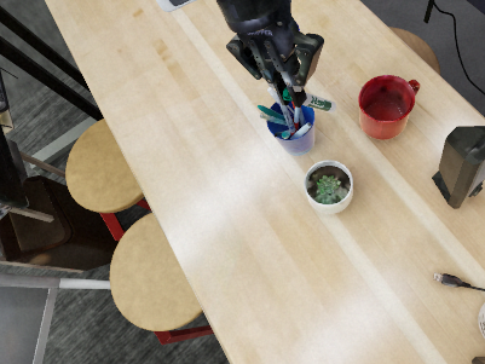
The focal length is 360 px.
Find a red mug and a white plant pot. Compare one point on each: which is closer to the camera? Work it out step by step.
Red mug: pixel (382, 115), depth ≈ 66.5 cm
White plant pot: pixel (329, 188), depth ≈ 59.7 cm
Comparison: 59.7 < 66.5
Closer to the camera: white plant pot
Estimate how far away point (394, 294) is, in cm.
57.1
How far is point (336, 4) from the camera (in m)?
0.769
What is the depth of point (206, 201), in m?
0.687
